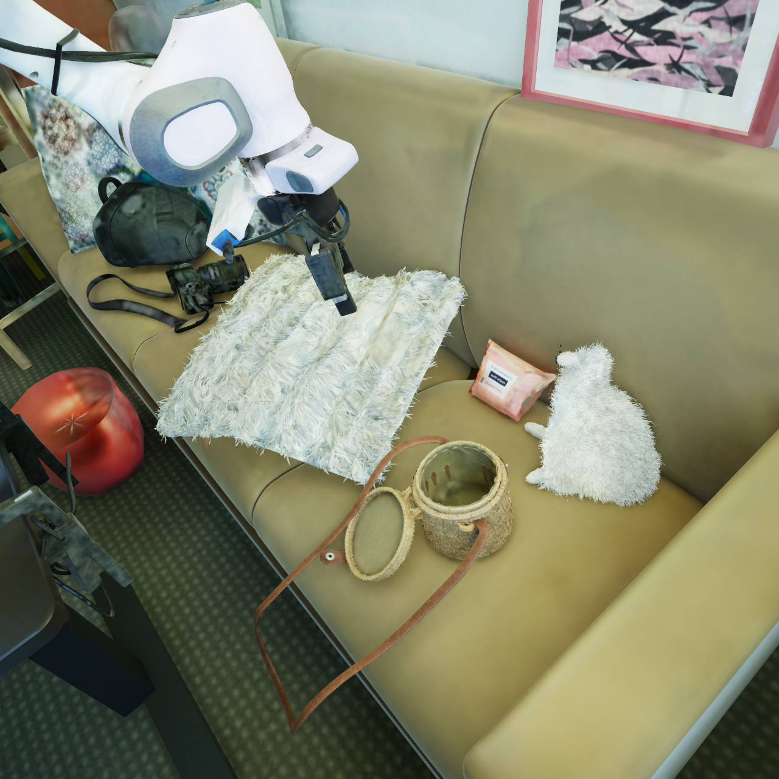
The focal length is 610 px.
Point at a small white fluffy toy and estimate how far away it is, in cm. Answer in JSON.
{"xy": [590, 445], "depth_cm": 87.0}
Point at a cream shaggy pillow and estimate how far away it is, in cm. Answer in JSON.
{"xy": [312, 355], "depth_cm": 103.3}
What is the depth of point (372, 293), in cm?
108.8
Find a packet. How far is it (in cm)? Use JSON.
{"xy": [496, 378], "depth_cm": 104.6}
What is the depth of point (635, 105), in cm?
83.4
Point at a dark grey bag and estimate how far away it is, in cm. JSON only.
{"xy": [141, 229], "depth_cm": 148.1}
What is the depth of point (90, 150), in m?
1.550
